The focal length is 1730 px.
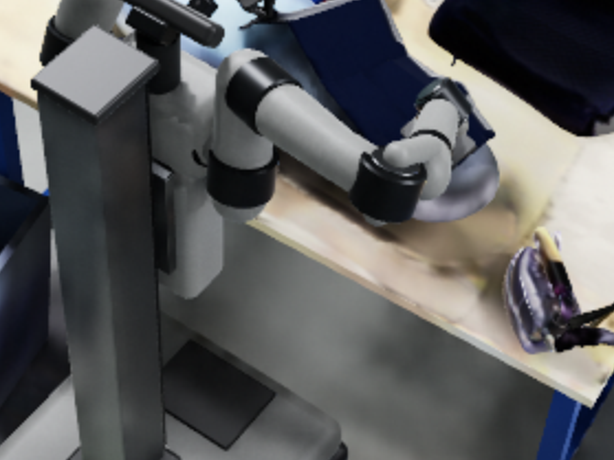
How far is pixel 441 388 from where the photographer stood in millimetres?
3405

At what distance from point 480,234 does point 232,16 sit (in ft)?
1.810

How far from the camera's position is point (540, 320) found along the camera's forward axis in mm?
2563

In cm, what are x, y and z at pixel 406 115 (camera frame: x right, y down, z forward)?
(15.6, -18.0, 271.1)

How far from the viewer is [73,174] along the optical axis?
230.0cm

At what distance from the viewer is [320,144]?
2.168 m

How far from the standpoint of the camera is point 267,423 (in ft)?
10.179

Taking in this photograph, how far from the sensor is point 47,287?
3316 mm

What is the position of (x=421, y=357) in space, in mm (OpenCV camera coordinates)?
(229, 255, 3449)

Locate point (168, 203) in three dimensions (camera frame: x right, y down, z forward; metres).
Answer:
(-0.195, -0.037, 2.451)

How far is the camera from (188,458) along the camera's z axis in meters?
3.053

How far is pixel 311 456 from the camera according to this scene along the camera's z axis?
3.074 meters

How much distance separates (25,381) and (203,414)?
0.458 m

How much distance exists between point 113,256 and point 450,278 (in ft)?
1.825

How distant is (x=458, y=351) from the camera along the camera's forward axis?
346.1 centimetres
